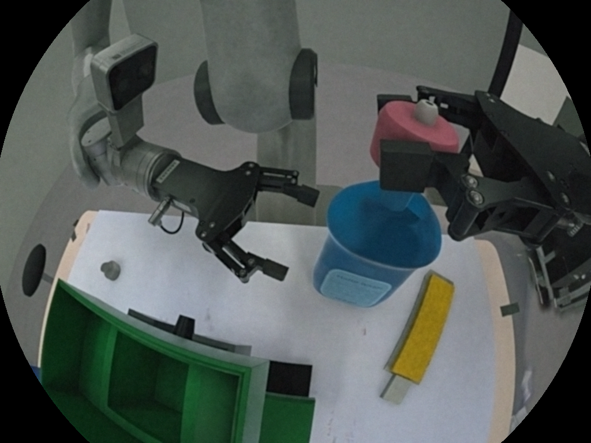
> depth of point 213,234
approx. 5.8 inches
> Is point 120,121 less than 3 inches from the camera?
no
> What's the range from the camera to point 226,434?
approx. 1.7 inches
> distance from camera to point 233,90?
approx. 7.4 inches
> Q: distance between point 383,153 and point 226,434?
approx. 4.4 inches
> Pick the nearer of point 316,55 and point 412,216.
point 412,216
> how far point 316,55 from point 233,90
approx. 15.7 inches
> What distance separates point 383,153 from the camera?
approx. 2.4 inches
